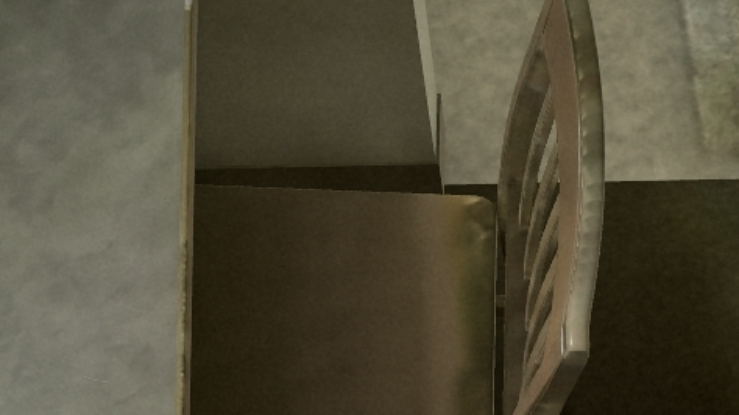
What distance is pixel (678,50) from the camera at? Tell me briefly.

Close to 2.66 m.

Pixel (187,36) or pixel (608,202): which one is nearer the camera? Tell me briefly.

The closer one is pixel (187,36).

Verify: pixel (487,172) has smaller depth from the camera than pixel (27,266).

No

Depth reading at pixel (265,250)? Tell me briefly.

Approximately 2.04 m.

What's the distance to pixel (738,389) from the camera position? Tell me briefly.

Maybe 2.37 m.

